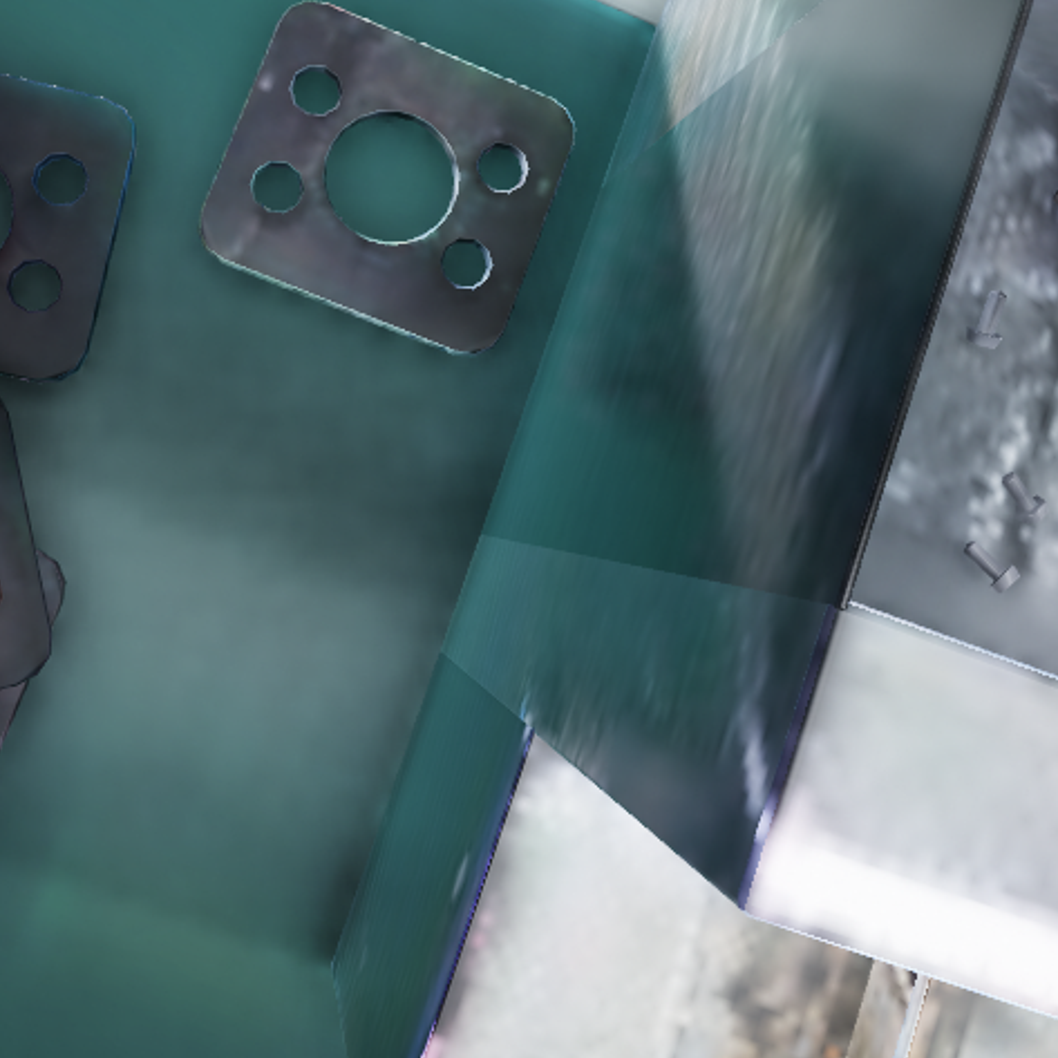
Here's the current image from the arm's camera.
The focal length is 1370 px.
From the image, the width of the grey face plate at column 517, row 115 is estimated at 59 mm.
